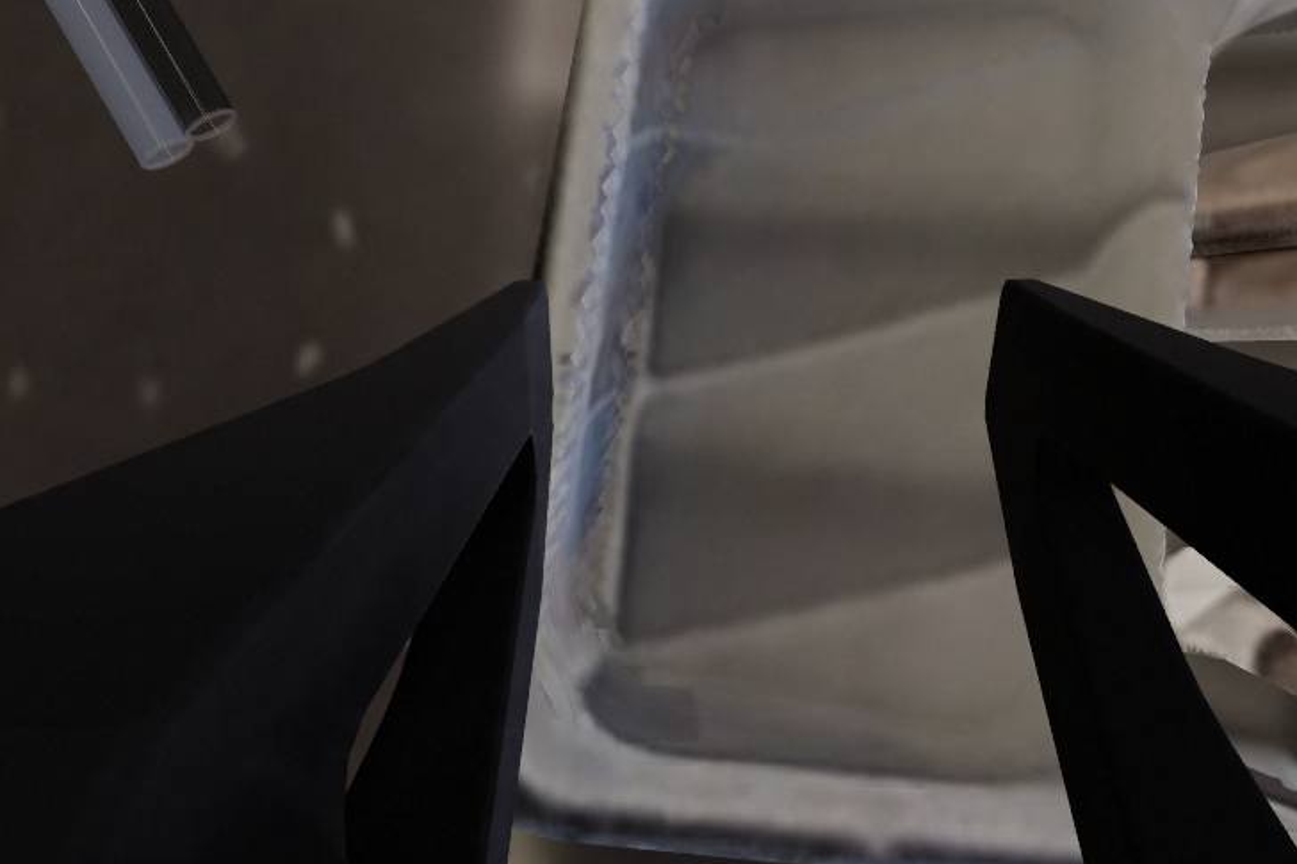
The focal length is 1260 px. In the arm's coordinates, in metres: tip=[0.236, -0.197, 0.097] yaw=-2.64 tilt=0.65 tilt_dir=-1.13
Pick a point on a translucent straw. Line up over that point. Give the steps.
Translucent straw: pixel (127, 68)
Going straight down, the gripper lands at: (685, 390)
Error right in the image ≈ -0.068 m
Error up in the image ≈ 0.032 m
Image right, in the arm's axes = (cos(yaw), sin(yaw)) = (cos(-2.64), sin(-2.64)) = (-0.877, -0.481)
Image up, in the arm's axes = (-sin(yaw), cos(yaw)) = (0.481, -0.877)
Move = error right · image right + error up · image up = -0.068 · (-0.877, -0.481) + 0.032 · (0.481, -0.877) = (0.075, 0.005) m
Target = tip + move = (0.236, -0.197) + (0.075, 0.005) = (0.311, -0.192) m
Length of the move = √(0.075² + 0.005²) = 0.075 m
Lined up before the move (within 0.02 m)? 0.075 ≥ 0.02, so no
